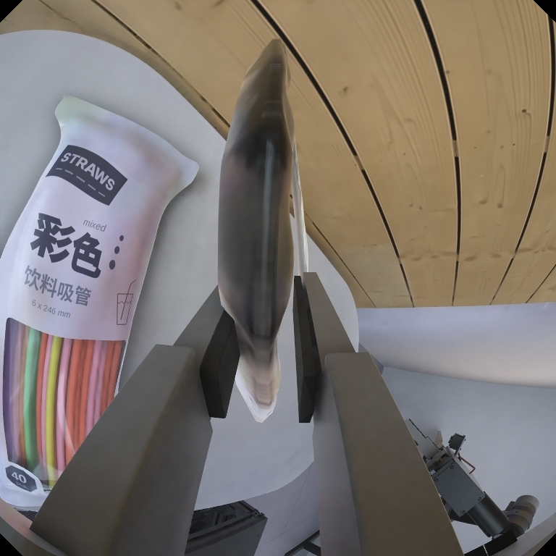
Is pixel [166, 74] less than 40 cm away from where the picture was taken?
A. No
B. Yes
B. Yes
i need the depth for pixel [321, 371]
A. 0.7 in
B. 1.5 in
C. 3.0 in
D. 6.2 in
B. 1.5 in
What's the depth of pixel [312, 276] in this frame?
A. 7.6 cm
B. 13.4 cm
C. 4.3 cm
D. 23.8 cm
A. 7.6 cm
